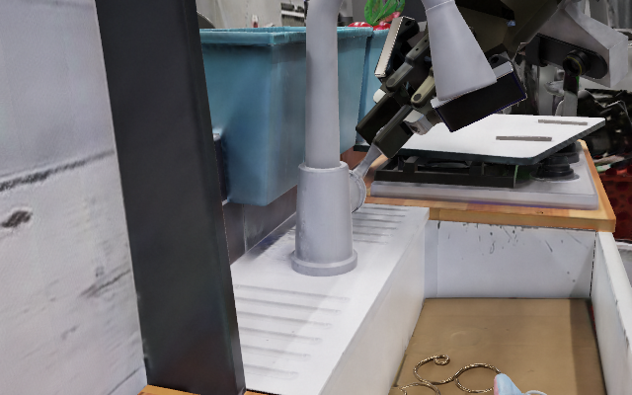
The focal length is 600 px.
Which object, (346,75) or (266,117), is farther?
(346,75)

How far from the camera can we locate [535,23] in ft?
1.391

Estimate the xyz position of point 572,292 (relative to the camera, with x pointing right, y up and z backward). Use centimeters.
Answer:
(23.5, -8.7, -55.1)

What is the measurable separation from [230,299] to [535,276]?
374 mm

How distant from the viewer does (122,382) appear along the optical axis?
0.922 ft

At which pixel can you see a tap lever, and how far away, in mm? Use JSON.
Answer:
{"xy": [356, 177], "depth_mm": 453}

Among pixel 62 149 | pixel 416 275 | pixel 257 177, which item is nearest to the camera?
pixel 62 149

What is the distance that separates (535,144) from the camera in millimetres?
619

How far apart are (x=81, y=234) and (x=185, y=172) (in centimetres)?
5.0

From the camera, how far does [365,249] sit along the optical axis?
47.2 centimetres

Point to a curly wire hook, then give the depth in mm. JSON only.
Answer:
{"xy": [454, 378], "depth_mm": 460}

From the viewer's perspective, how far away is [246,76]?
397 millimetres

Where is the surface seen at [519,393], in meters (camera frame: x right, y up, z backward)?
(0.124, -0.120, -0.366)

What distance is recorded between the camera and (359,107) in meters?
0.653

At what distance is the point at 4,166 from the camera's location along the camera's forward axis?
0.698ft

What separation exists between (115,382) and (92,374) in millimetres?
18

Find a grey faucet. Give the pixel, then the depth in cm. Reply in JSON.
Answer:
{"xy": [322, 39], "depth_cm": 39.5}

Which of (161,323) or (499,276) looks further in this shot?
(499,276)

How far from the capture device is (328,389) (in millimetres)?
302

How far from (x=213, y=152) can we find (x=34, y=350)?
10.5cm
